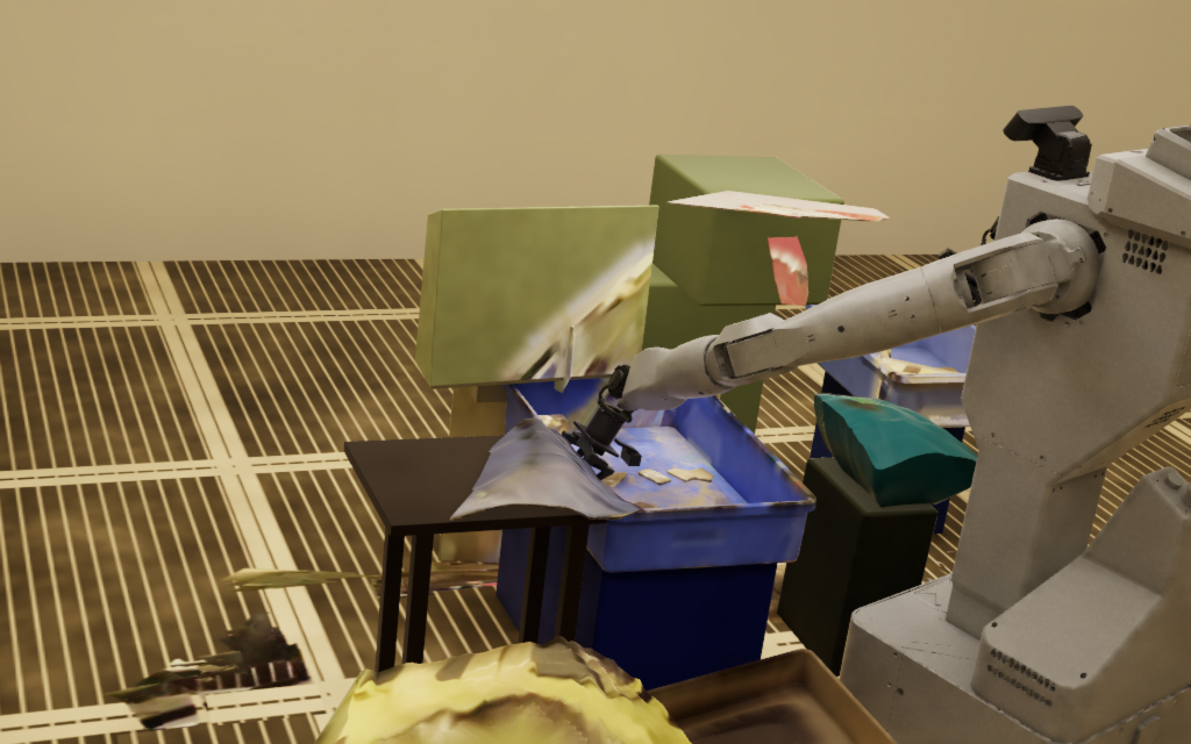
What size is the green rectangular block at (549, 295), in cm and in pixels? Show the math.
Actual size ~ 45.9 cm
Opposite edges: (421, 289), (647, 301)
Size in the image = sqrt((647 - 421)**2 + (301 - 289)**2) = 226 px
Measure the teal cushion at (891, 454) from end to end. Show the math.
Actual size ~ 34.8 cm
Opposite edges: (814, 405), (954, 495)
Size in the image = sqrt((954 - 814)**2 + (495 - 405)**2) = 166 px
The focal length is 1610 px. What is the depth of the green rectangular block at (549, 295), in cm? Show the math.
Depth = focal length * actual size / size in the image = 1610 * 45.9 / 226 = 327.0 cm
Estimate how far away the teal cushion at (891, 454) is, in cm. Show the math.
Depth = focal length * actual size / size in the image = 1610 * 34.8 / 166 = 337.5 cm
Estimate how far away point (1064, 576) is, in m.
2.779
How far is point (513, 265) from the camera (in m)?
3.072
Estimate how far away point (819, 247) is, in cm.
359.7
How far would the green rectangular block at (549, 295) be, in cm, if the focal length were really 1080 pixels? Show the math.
Depth = focal length * actual size / size in the image = 1080 * 45.9 / 226 = 219.3 cm
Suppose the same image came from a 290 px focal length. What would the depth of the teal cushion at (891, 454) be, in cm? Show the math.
Depth = focal length * actual size / size in the image = 290 * 34.8 / 166 = 60.8 cm
